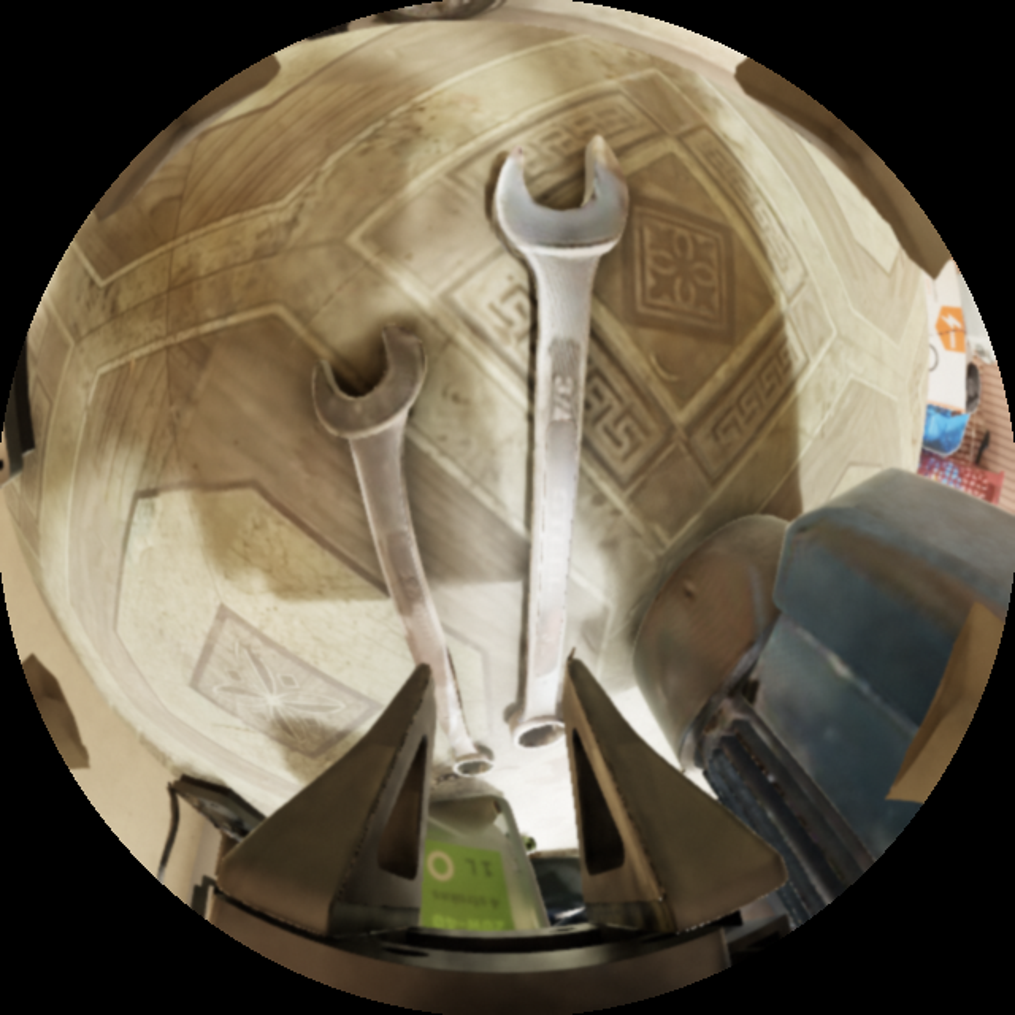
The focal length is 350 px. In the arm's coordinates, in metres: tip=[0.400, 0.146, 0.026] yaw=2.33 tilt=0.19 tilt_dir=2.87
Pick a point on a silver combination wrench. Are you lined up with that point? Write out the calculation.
Silver combination wrench: pixel (562, 298)
Going straight down, the gripper lands at: (485, 608)
Gap right in the image ≈ 0.021 m
Gap up in the image ≈ 0.101 m
Image right, in the arm's axes = (cos(yaw), sin(yaw)) = (cos(2.33), sin(2.33)) = (-0.688, 0.725)
Image up, in the arm's axes = (-sin(yaw), cos(yaw)) = (-0.725, -0.688)
Move = gap right × image right + gap up × image up = 0.021 × (-0.688, 0.725) + 0.101 × (-0.725, -0.688) = (-0.088, -0.054) m
Target = tip + move = (0.400, 0.146) + (-0.088, -0.054) = (0.312, 0.092) m
Length of the move = √((-0.088)² + (-0.054)²) = 0.103 m
Lined up (within 0.02 m)? 0.103 ≥ 0.02, so no
